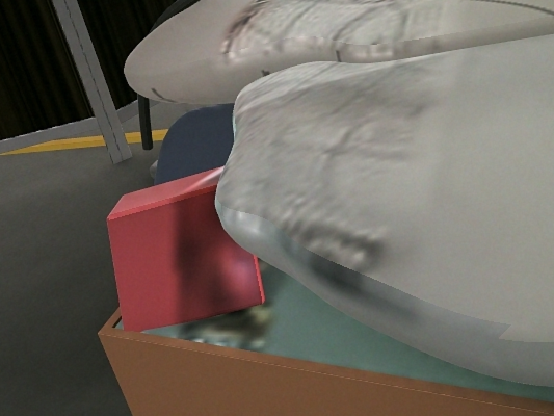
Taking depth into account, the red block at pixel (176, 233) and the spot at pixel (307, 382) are 9 centimeters apart.
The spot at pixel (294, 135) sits 27 centimeters from the camera.
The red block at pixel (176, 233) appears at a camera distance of 31 centimeters.
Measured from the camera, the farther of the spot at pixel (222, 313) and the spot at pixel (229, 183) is the spot at pixel (222, 313).
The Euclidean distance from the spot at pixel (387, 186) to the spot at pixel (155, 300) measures 13 centimeters.
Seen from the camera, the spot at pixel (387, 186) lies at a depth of 21 centimeters.
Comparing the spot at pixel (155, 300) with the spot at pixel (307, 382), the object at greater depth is the spot at pixel (155, 300).
